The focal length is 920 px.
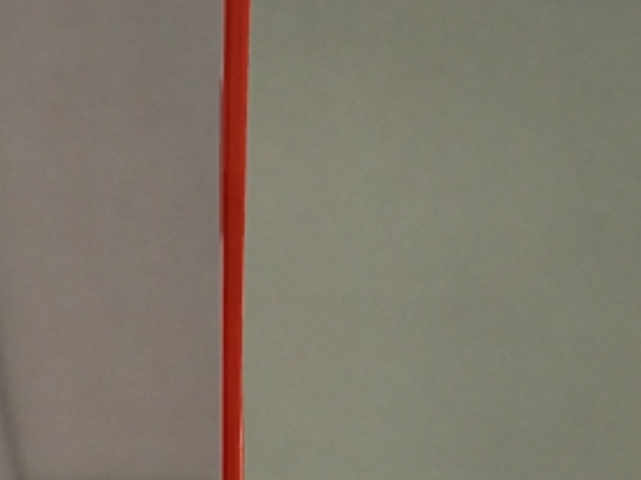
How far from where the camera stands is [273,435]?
1.20 meters

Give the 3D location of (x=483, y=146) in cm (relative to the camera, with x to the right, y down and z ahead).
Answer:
(21.9, -12.6, 129.9)

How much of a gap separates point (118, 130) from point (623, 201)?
1.08 metres

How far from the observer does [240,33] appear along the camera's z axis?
0.09 metres

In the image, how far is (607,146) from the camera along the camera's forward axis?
132.0 cm

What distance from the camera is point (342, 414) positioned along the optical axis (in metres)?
1.21

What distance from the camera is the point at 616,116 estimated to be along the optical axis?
1329 millimetres

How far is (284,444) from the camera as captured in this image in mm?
1196

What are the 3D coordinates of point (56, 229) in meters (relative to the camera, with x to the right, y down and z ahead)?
(-0.109, -0.004, 0.369)

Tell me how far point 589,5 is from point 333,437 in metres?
0.70

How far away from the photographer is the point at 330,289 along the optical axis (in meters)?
1.24

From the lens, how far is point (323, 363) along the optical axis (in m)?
1.22

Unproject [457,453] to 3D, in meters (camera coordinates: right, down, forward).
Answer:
(0.178, 0.282, 1.220)

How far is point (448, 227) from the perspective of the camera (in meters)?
1.27
